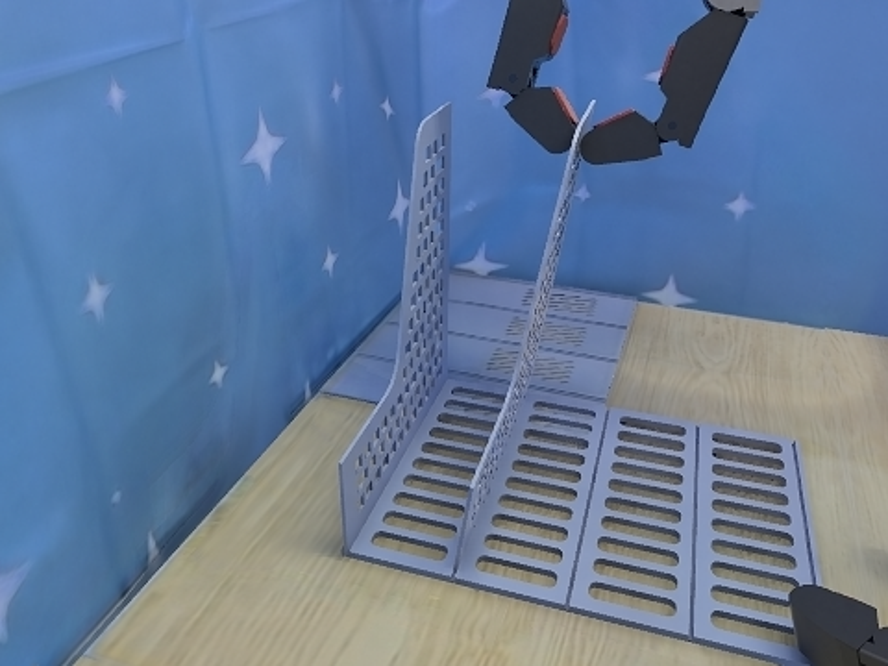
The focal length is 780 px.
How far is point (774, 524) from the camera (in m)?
0.596
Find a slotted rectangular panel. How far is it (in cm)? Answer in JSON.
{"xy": [689, 615], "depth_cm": 52.0}
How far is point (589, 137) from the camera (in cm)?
55.9
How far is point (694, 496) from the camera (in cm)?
63.1
